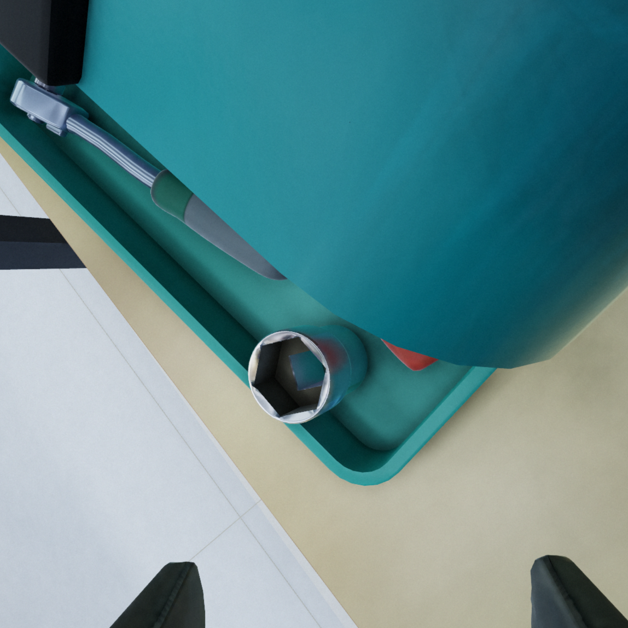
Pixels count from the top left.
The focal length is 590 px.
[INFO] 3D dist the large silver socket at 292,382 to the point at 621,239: 17.9cm
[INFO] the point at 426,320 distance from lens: 3.8cm
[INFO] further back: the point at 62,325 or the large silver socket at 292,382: The point at 62,325
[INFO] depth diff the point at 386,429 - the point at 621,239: 18.7cm
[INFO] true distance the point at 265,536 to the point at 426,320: 118.2cm
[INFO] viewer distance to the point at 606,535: 19.6cm
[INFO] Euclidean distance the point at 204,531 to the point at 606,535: 111.0cm
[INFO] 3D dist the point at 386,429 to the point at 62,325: 123.1cm
